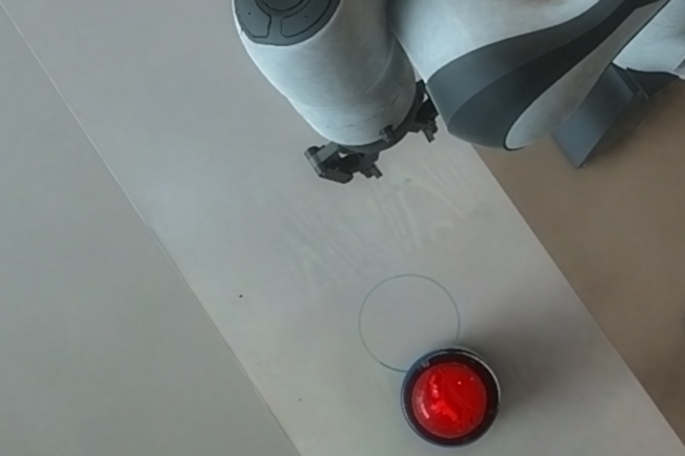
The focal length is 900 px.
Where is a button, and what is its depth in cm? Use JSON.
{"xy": [452, 377], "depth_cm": 94.6}
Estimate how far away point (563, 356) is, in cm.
105.0
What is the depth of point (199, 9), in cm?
112.1
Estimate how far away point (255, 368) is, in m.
1.091
